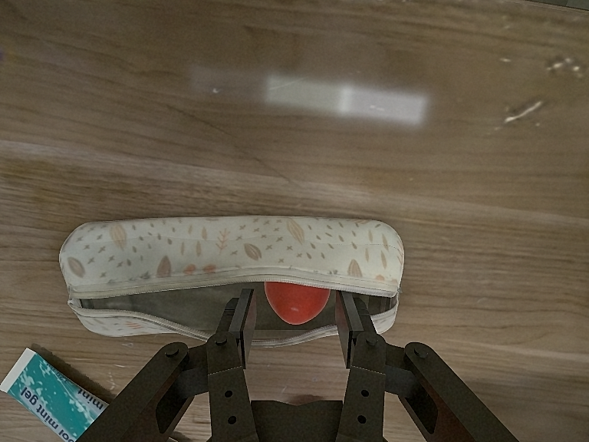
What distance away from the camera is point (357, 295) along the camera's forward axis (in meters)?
0.207

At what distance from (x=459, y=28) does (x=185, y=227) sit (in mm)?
185

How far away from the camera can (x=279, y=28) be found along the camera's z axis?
0.152m

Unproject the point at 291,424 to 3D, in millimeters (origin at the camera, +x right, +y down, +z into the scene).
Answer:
(-1, 63, 90)

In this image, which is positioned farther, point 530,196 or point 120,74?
point 530,196

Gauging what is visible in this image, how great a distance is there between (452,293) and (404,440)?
154mm

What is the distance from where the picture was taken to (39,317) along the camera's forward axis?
0.708 feet

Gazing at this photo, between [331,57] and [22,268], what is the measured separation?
24.6 centimetres

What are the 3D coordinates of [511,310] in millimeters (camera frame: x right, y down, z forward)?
(158, 65, 212)

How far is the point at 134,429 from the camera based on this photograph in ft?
0.296

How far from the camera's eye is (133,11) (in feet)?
0.492

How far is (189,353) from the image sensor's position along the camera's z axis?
0.122 m

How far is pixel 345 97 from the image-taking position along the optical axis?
16.4 centimetres

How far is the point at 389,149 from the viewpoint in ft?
0.568

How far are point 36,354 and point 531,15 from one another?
38.4 cm

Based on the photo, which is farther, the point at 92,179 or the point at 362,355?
the point at 92,179

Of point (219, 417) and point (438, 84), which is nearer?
point (219, 417)

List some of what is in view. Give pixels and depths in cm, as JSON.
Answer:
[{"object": "teal toothpaste tube", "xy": [70, 416], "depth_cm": 21.7}]
